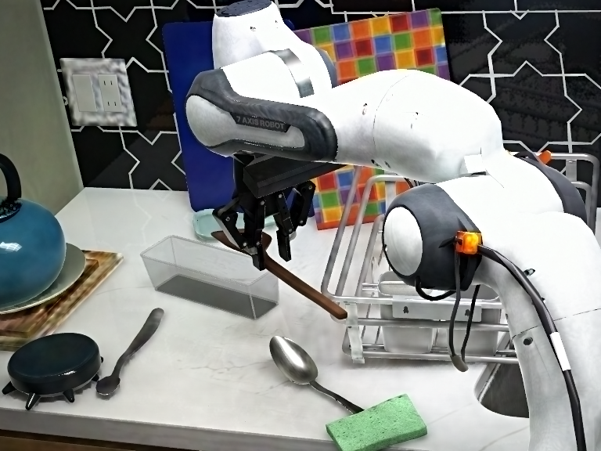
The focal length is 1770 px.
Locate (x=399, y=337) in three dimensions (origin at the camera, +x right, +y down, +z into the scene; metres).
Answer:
(0.128, 0.144, 2.283)

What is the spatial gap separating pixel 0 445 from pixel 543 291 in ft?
3.39

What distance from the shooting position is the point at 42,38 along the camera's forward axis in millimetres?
2865

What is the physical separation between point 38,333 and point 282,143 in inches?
29.27

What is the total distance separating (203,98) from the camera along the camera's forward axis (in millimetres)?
1994

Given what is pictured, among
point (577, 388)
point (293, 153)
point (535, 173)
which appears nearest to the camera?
point (577, 388)

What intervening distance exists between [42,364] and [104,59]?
24.73 inches

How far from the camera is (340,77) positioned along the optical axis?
261.1 cm

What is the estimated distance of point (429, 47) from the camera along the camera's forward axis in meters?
2.60

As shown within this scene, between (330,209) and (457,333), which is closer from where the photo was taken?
(457,333)

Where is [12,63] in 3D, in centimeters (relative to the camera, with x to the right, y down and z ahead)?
(-45.4, -25.6, 278.8)

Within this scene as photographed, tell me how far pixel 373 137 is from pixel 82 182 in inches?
49.23

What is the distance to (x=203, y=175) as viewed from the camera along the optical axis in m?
2.80

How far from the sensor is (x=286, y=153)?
6.287 ft

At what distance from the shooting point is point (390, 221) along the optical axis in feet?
5.68

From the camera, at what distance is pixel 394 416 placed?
7.130 feet

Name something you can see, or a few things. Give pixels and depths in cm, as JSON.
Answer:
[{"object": "metal dish rack", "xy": [352, 343], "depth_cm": 230.1}, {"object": "brown wooden spoon", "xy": [275, 267], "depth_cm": 224.6}, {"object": "metal utensil", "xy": [285, 351], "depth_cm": 233.8}, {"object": "dark grey utensil", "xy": [151, 322], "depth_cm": 251.4}, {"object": "black round kitchenware", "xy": [77, 360], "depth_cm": 240.6}, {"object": "clear rectangular container", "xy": [226, 288], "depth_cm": 248.4}]

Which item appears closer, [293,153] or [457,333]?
[293,153]
